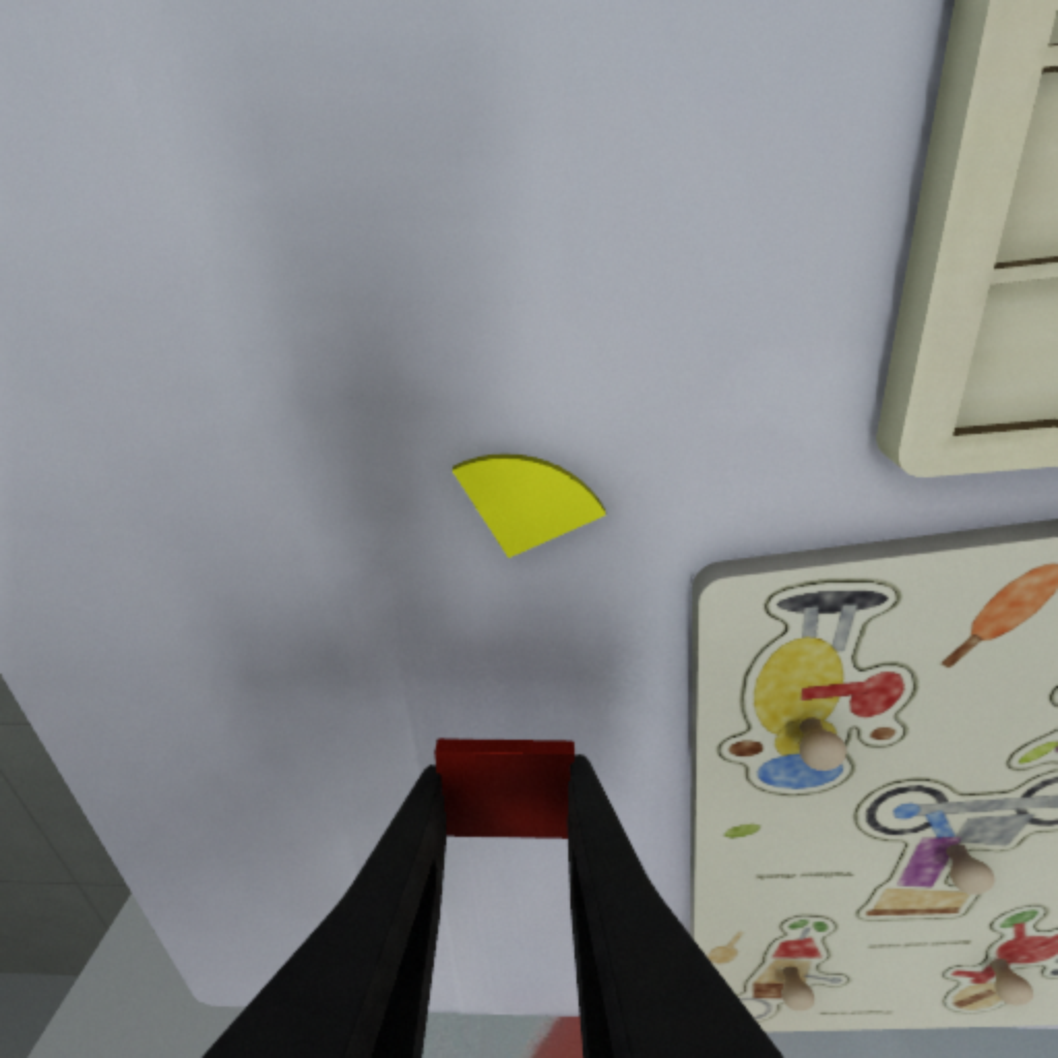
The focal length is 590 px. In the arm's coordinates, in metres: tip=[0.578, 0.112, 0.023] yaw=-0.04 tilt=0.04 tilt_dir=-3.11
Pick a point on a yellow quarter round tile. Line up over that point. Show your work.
Yellow quarter round tile: pixel (536, 515)
Where the gripper would land: (519, 633)
Error right in the picture: about 0.005 m
Error up in the picture: about 0.036 m
Picture right, in the arm's axes = (cos(yaw), sin(yaw)) = (cos(-0.04), sin(-0.04)) = (0.999, -0.040)
Picture up, in the arm's axes = (-sin(yaw), cos(yaw)) = (0.040, 0.999)
Move = error right * picture right + error up * picture up = 0.005 * (0.999, -0.040) + 0.036 * (0.040, 0.999) = (0.006, 0.036) m
New position = tip + move = (0.578, 0.112) + (0.006, 0.036) = (0.584, 0.148) m
Distance to move = sqrt(0.006^2 + 0.036^2) = 0.036 m
Lined up already (within 0.02 m)? 0.036 >= 0.02, so no
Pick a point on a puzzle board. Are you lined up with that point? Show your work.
Puzzle board: pixel (759, 866)
Where the gripper would land: (519, 633)
Error right in the picture: about 0.073 m
Error up in the picture: about -0.082 m
Picture right, in the arm's axes = (cos(yaw), sin(yaw)) = (cos(-0.04), sin(-0.04)) = (0.999, -0.040)
Picture up, in the arm's axes = (-sin(yaw), cos(yaw)) = (0.040, 0.999)
Move = error right * picture right + error up * picture up = 0.073 * (0.999, -0.040) + (-0.082) * (0.040, 0.999) = (0.070, -0.085) m
New position = tip + move = (0.578, 0.112) + (0.070, -0.085) = (0.648, 0.027) m
Distance to move = sqrt(0.070^2 + (-0.085)^2) = 0.110 m
Lined up (within 0.02 m)? 0.110 >= 0.02, so no
